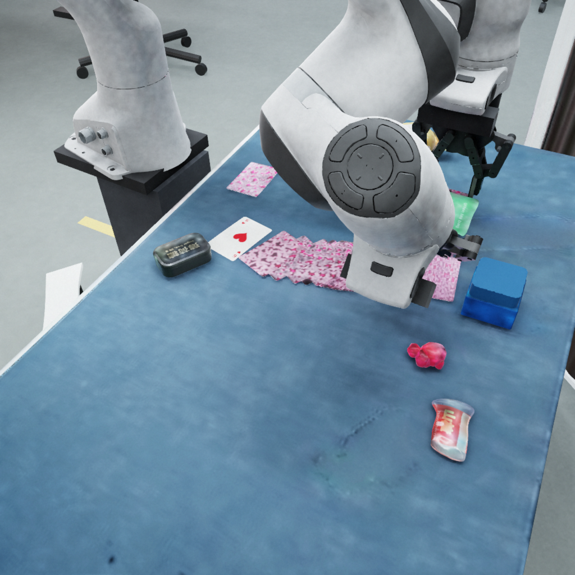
Query: I'm trying to tell which is farther from the camera, the pink card located at [251, 182] or the blue block located at [486, 299].
Result: the pink card
Query: Out of the red wrapped snack located at [452, 442] and the point at [502, 182], which is closer in?
Result: the red wrapped snack located at [452, 442]
Query: How far apart are the black tin located at [188, 250] and the pink card located at [251, 182] in real space, point to point? Use cm.
Result: 21.0 centimetres
Query: Which would the camera see as farther away: the point at [155, 499] or the black tin located at [188, 250]?
Result: the black tin located at [188, 250]
Query: Could you tell me how far apart the red wrapped snack located at [452, 442] and the point at [33, 521] really are? Use cm.
Result: 42.0 centimetres
Query: Range to the point at [33, 521]? Use cm.
Result: 55.1 centimetres
Query: Depth reading at the point at [557, 346]? Use cm.
Result: 68.7 centimetres
Query: Between the point at [192, 397] and the blue block located at [486, 299], how far is it? Use cm.
Result: 36.8 centimetres
